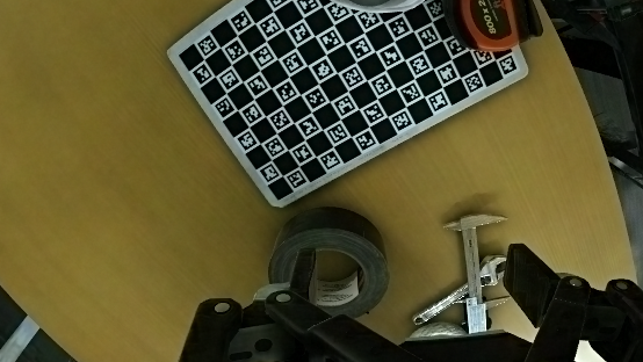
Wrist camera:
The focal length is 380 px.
Prompt: which direction should the robot hand go, and how much, to face the adjustable spanner at pixel (461, 290) straight on
[cm]
Response: right: 11.7 cm, down: 17.0 cm

Prompt: which direction should the robot hand go, and how much, to face the silver calipers at pixel (482, 319) straight on
[cm]
Response: right: 15.2 cm, down: 21.6 cm

Prompt: Estimate how much forward motion is left before the fingertips draw level with the adjustable spanner at pixel (461, 290). [cm]
Response: approximately 23.0 cm

Prompt: what is distance of the silver calipers at pixel (482, 319) to the camera
[cm]
Response: approximately 45.5 cm

Prompt: How far in the gripper's pointing direction does the spot at pixel (405, 334) lie beyond the fingertips? [cm]
Response: approximately 25.0 cm

